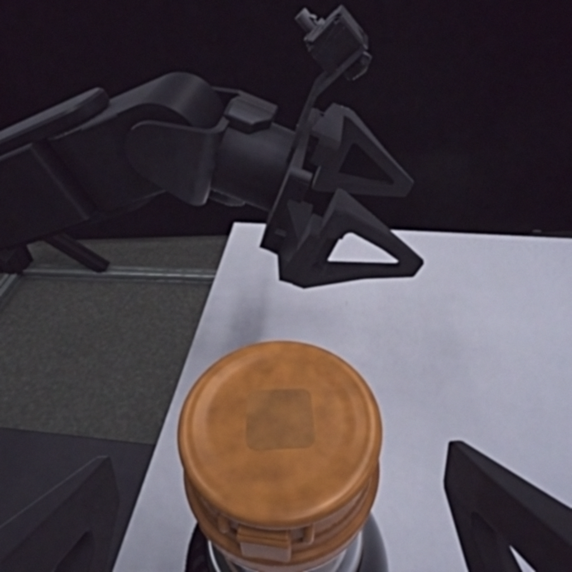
### What two moves in the plane normal to the approach direction would put the TCP in line with pixel column 162, row 189? Round it. Answer in a sentence.
Move the gripper 8 centimetres to the left and 2 centimetres up.

### find the forward offset of pixel column 419, row 259 from the fingertips along the gripper's axis
Round it. Tell me briefly.
Something like 19 centimetres.

### How far is pixel column 463, row 352 from the end of the gripper fingers? Round it. Answer in a sentence.
It measures 33 centimetres.

